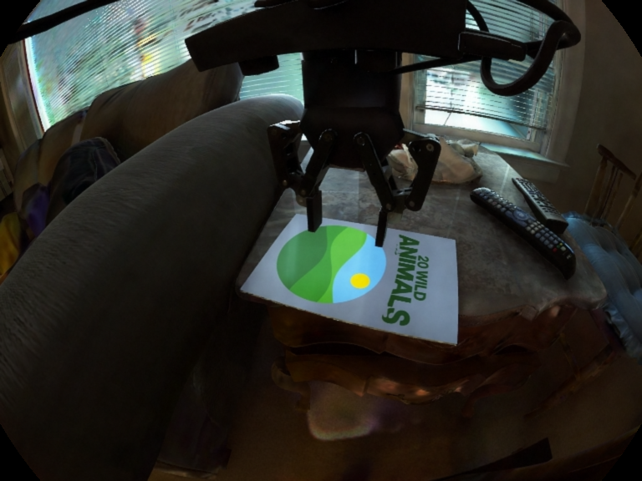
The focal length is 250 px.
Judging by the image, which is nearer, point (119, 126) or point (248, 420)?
point (119, 126)

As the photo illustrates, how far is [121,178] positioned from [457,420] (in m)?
0.921

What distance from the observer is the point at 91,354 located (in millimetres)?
107

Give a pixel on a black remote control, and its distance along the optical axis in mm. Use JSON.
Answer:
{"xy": [530, 227], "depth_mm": 270}

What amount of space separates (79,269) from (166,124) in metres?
0.466

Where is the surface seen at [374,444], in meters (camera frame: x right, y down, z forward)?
(0.146, 0.564, 0.534)

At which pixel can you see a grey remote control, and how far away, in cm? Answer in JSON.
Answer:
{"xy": [541, 205], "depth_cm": 32.2}

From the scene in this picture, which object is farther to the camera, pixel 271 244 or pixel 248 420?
pixel 248 420

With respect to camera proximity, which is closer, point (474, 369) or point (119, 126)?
point (474, 369)

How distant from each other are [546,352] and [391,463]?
702 millimetres

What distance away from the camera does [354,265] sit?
281 mm

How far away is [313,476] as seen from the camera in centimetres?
47.2

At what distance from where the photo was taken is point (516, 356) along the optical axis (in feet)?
0.971

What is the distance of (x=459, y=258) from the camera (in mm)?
284

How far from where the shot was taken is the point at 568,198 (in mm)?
775

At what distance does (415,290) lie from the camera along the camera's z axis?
248 millimetres

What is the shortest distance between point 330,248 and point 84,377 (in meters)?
0.278

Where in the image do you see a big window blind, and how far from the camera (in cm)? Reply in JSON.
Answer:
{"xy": [236, 9], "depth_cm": 58.9}

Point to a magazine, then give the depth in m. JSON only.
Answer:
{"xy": [415, 281], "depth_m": 0.256}

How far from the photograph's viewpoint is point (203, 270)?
228mm

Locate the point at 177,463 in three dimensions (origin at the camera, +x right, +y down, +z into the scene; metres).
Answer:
(-0.286, 0.446, 0.309)
